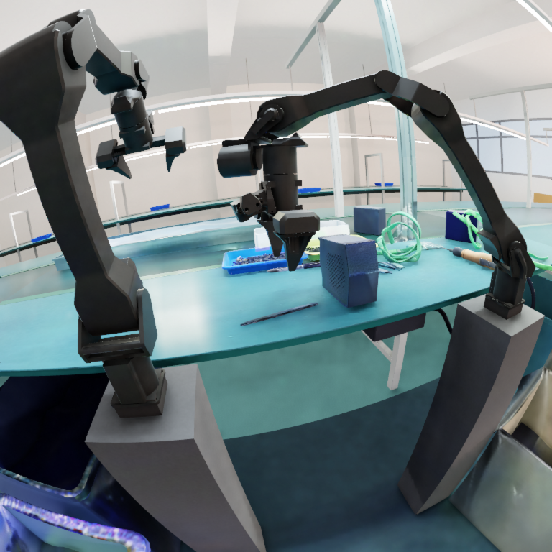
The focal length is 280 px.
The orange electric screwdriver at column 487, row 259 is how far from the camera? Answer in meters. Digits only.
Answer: 0.580
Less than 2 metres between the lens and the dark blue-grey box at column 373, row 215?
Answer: yes
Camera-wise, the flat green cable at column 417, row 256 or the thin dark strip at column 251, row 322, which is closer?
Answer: thin dark strip
